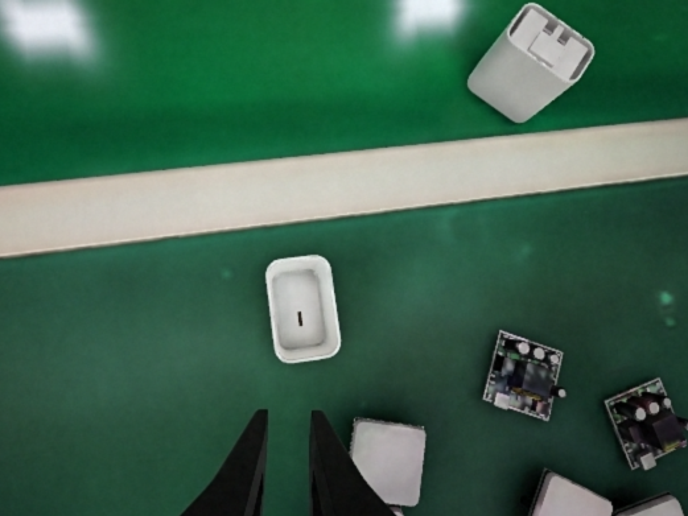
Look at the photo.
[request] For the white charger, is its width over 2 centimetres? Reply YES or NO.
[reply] YES.
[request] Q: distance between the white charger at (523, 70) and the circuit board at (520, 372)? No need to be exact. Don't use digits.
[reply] Sixteen centimetres.
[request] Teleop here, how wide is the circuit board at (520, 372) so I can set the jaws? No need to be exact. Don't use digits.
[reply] Four centimetres.
